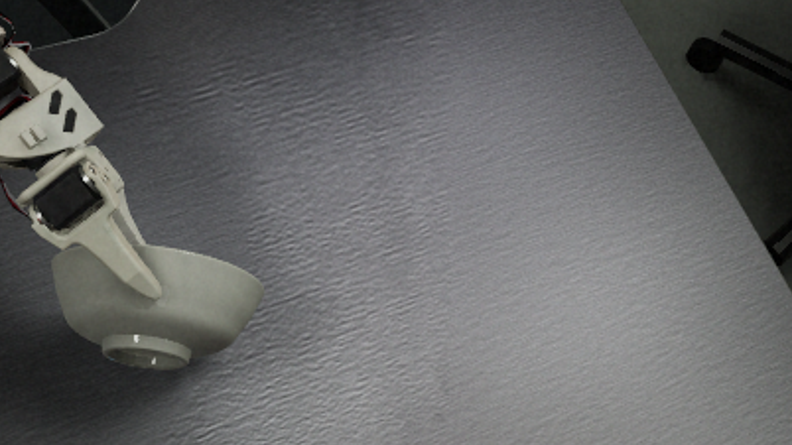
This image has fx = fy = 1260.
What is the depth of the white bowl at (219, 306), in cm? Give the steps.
True size: about 12.2 cm
Edges: (57, 296), (251, 318)
Apparent size = sqrt((251 - 57)^2 + (318 - 296)^2) = 195 px
Depth = focal length * true size / apparent size = 1260 * 12.2 / 195 = 78.8 cm
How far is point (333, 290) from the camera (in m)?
0.93
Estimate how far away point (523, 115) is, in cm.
104.8
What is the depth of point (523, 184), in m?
1.01
